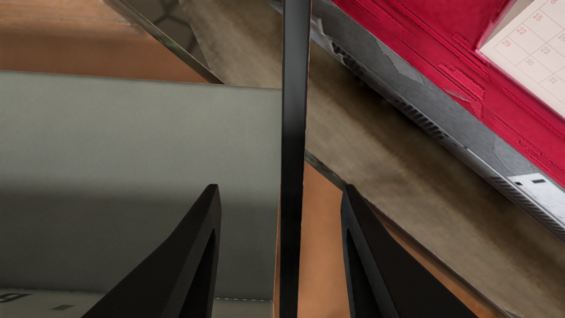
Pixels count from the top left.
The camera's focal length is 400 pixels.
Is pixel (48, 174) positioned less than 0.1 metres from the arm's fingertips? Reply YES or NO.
NO.
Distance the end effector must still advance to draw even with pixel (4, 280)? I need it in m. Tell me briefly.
Something like 0.062 metres.
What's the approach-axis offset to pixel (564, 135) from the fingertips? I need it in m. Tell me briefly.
Pixel (564, 135) is 0.192 metres ahead.
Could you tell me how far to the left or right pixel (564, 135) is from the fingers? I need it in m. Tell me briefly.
Roughly 0.263 metres right for pixel (564, 135).
